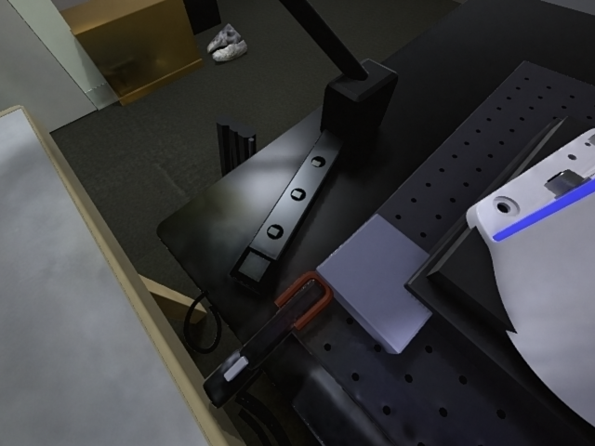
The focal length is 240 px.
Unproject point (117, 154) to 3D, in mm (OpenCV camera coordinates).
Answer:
(-990, -373, 1232)

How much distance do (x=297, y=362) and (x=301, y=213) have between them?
0.128 m

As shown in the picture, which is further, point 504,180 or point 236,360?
point 504,180

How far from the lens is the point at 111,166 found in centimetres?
119.3

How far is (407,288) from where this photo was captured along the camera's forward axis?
17.2 cm

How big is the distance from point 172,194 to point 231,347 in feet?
2.464

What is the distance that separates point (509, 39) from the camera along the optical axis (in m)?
0.408

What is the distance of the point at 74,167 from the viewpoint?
1.186 m

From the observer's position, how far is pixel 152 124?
1.339 metres

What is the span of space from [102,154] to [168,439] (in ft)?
5.101

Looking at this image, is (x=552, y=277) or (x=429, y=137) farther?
(x=429, y=137)

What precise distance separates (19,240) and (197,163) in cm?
109.2

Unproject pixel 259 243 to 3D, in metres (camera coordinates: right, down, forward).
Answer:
(-0.036, 0.019, 0.217)

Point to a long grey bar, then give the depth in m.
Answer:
(266,250), 0.214 m

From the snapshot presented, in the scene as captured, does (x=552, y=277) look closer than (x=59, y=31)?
Yes

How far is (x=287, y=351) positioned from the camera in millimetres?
194

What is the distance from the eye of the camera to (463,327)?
159 millimetres

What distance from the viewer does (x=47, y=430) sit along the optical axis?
0.146 meters
